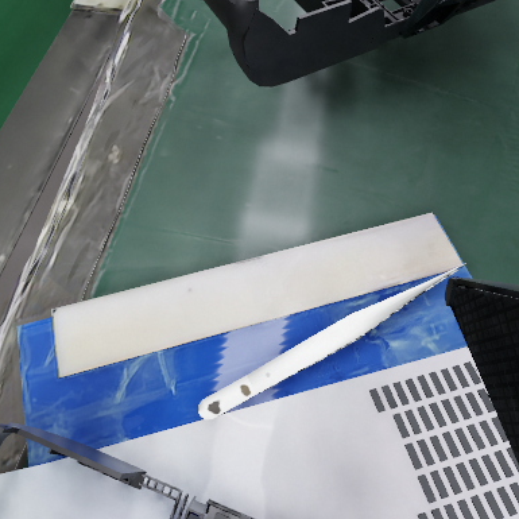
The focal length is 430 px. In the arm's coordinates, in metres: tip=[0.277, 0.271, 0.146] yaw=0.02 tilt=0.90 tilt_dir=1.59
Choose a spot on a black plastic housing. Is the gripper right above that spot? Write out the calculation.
Black plastic housing: pixel (221, 515)
Where the gripper would land: (227, 380)
Error right in the image ~ -0.002 m
Error up in the image ~ -0.048 m
Image right, in the arm's axes = (cos(yaw), sin(yaw)) = (cos(0.02), sin(0.02)) = (1.000, 0.020)
Image up, in the arm's axes = (-sin(yaw), cos(yaw)) = (-0.020, 1.000)
Move = error right * image right + error up * image up = -0.002 * (1.000, 0.020) + (-0.048) * (-0.020, 1.000) = (-0.001, -0.048) m
Target = tip + move = (0.277, 0.271) + (-0.001, -0.048) = (0.276, 0.223) m
Distance to move = sqrt((-0.001)**2 + (-0.048)**2) = 0.048 m
Lined up (within 0.02 m)? 0.048 >= 0.02, so no
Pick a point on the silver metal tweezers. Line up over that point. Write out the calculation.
Silver metal tweezers: pixel (361, 321)
Where the gripper would land: (227, 380)
Error right in the image ~ 0.057 m
Error up in the image ~ 0.022 m
Image right, in the arm's axes = (cos(yaw), sin(yaw)) = (cos(0.02), sin(0.02)) = (1.000, 0.020)
Image up, in the arm's axes = (-sin(yaw), cos(yaw)) = (-0.020, 1.000)
Move = error right * image right + error up * image up = 0.057 * (1.000, 0.020) + 0.022 * (-0.020, 1.000) = (0.057, 0.023) m
Target = tip + move = (0.277, 0.271) + (0.057, 0.023) = (0.334, 0.294) m
Distance to move = sqrt(0.057**2 + 0.023**2) = 0.061 m
Lined up to begin with (within 0.02 m)? 0.061 >= 0.02, so no
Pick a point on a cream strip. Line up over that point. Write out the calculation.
Cream strip: pixel (316, 271)
Where the gripper would land: (227, 380)
Error right in the image ~ 0.043 m
Error up in the image ~ 0.049 m
Image right, in the arm's axes = (cos(yaw), sin(yaw)) = (cos(0.02), sin(0.02)) = (1.000, 0.020)
Image up, in the arm's axes = (-sin(yaw), cos(yaw)) = (-0.020, 1.000)
Move = error right * image right + error up * image up = 0.043 * (1.000, 0.020) + 0.049 * (-0.020, 1.000) = (0.042, 0.050) m
Target = tip + move = (0.277, 0.271) + (0.042, 0.050) = (0.319, 0.321) m
Distance to move = sqrt(0.042**2 + 0.050**2) = 0.065 m
Lined up to begin with (within 0.02 m)? 0.065 >= 0.02, so no
